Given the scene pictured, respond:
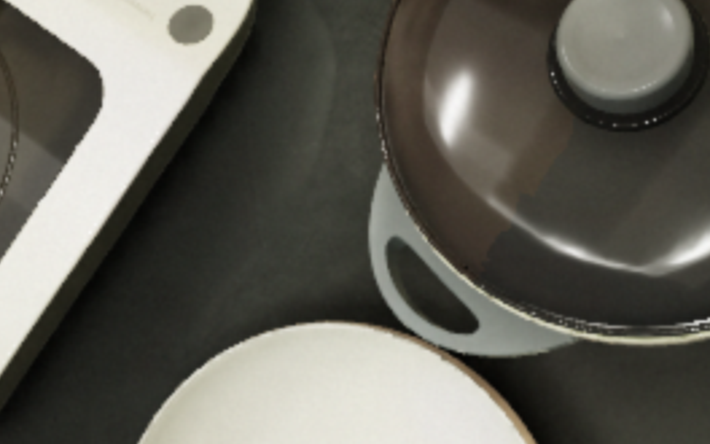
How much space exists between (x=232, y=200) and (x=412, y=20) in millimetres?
101

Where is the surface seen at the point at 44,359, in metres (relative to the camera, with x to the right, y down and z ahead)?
(-0.097, 0.043, 0.348)

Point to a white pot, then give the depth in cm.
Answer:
[501, 321], 25.9 cm

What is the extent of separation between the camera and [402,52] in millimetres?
260

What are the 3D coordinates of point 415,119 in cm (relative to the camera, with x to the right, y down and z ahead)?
(1.3, -2.3, 25.5)

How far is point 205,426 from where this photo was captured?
0.312 metres

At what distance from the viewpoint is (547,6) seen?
0.803 feet

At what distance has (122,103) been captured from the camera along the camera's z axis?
316 mm

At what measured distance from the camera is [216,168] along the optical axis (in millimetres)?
341

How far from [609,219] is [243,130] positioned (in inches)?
5.45

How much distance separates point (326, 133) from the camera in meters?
0.333

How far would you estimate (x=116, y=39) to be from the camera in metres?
0.320

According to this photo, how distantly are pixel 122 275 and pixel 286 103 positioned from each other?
0.073m

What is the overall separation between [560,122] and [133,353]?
16.0 centimetres

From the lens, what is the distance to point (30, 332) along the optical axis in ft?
1.034
